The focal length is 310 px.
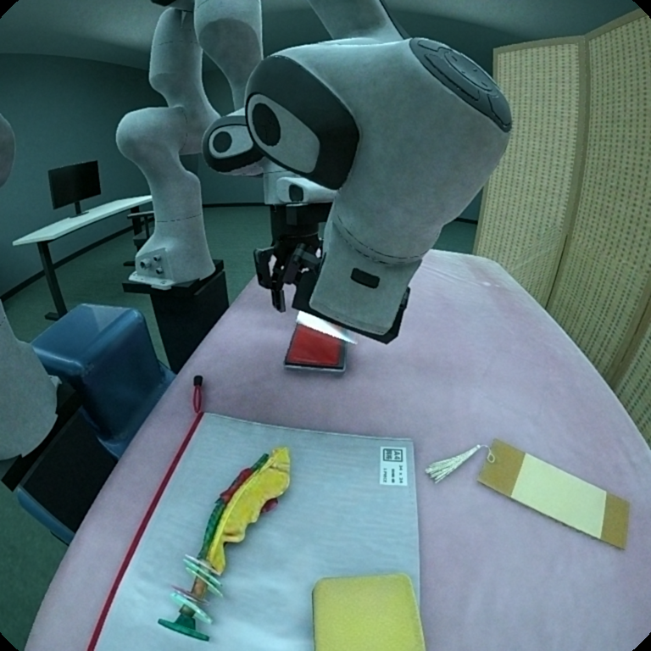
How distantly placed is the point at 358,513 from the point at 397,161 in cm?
27.3

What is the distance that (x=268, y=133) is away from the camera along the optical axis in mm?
174

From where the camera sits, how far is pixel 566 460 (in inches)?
10.59

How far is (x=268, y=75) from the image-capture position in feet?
0.47

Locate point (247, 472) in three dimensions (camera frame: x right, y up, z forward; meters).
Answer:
(-0.072, -0.137, 0.258)

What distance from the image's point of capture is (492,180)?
1206mm

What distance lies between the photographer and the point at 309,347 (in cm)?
43.6

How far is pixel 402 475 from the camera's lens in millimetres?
275

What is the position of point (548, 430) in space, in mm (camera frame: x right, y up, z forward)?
(293, -137, 314)

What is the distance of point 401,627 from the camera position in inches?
5.03

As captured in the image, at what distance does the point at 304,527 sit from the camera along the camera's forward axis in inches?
8.89

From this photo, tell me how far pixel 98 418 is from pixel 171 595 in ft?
1.25

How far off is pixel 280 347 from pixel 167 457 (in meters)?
0.24

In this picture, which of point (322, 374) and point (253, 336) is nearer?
point (322, 374)

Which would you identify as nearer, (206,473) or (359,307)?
(359,307)

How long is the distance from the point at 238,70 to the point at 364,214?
0.44 m

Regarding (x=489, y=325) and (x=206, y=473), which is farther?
(x=489, y=325)
